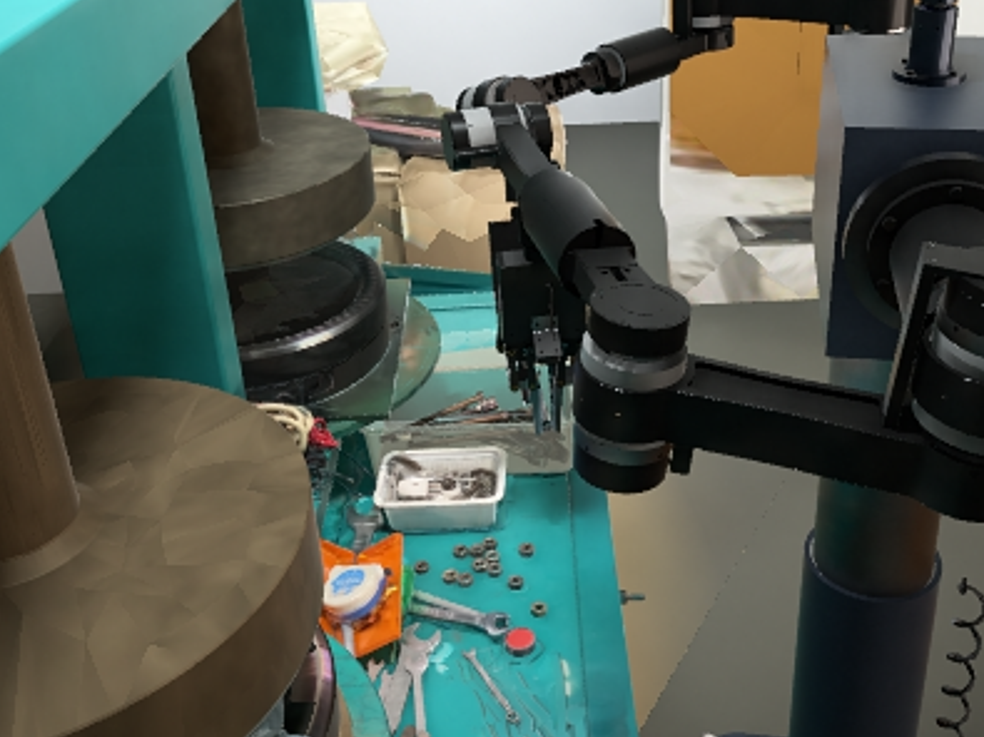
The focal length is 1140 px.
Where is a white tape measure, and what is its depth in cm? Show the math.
Location: (367, 586)
Endpoints: (358, 565), (358, 619)
Size in the image = 619 - 565 = 54 px
True size: about 5.8 cm
Distance from the camera = focal length * true size / size in the image = 1140 * 5.8 / 54 = 122.4 cm
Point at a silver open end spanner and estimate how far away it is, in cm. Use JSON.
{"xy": [422, 646], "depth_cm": 121.3}
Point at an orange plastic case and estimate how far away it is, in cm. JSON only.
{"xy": [384, 553], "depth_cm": 130.6}
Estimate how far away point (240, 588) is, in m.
0.73
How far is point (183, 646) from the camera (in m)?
0.68
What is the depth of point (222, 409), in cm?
91.8
